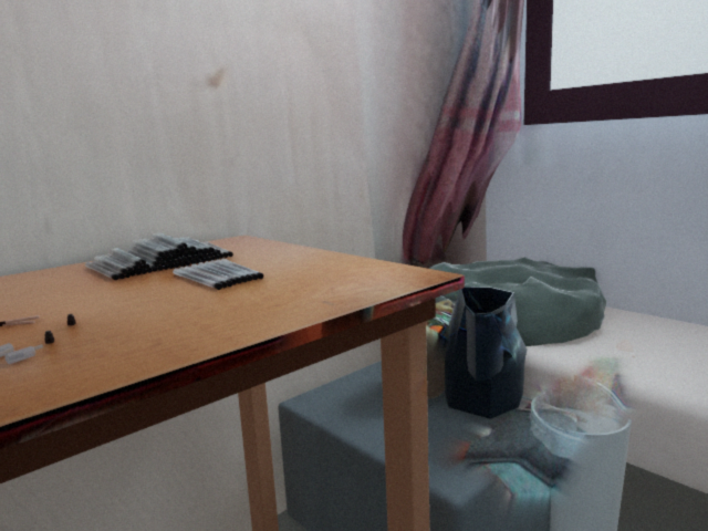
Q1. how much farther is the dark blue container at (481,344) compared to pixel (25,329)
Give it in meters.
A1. 0.46 m more distance.

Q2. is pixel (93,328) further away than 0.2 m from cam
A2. Yes.

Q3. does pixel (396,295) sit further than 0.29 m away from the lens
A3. Yes.

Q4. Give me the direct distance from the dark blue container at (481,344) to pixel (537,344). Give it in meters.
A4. That's roughly 0.34 m.

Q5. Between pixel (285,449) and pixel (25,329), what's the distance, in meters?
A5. The distance is about 0.82 m.

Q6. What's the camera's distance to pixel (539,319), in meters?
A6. Somewhere near 1.37 m.

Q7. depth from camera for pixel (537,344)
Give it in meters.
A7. It's 1.35 m away.

